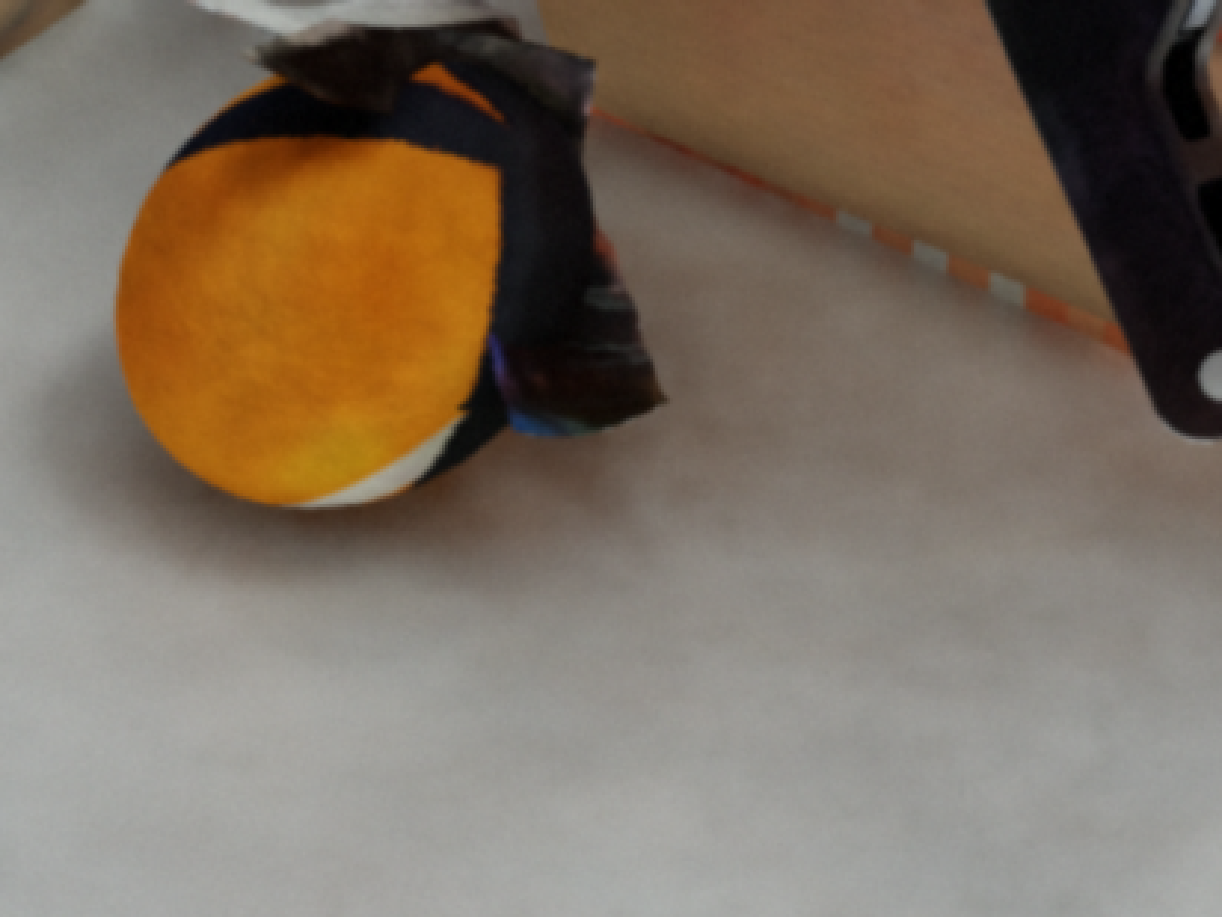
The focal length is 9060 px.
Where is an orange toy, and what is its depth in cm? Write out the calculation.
Location: (392, 218)
Edge pixels: (119, 286), (586, 183)
Span in pixels = √((586 - 119)² + (286 - 183)²) = 478 px
Physical span ≈ 5.5 cm
Depth = focal length · physical span / span in pixels = 9060 · 5.5 / 478 = 104.2 cm
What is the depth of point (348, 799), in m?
1.01
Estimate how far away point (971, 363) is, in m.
1.09
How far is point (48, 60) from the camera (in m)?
1.12
